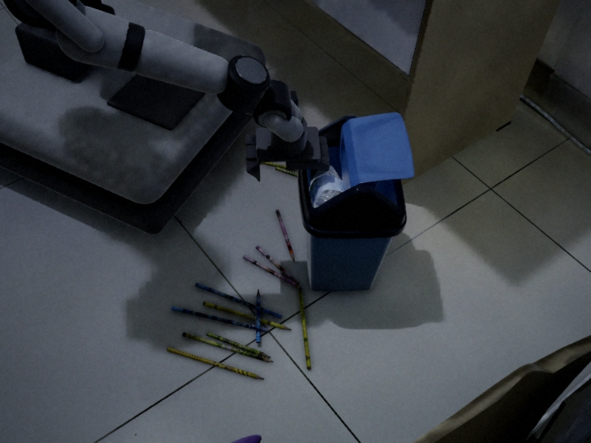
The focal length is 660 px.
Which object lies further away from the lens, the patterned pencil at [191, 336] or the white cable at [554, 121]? The white cable.
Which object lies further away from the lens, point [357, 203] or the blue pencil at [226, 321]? The blue pencil at [226, 321].
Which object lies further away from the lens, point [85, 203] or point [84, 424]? Point [85, 203].
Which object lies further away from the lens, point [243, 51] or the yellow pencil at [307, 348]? Point [243, 51].
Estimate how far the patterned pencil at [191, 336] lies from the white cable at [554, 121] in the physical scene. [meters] ~1.00 metres.
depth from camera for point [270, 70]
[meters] ~1.66 metres.
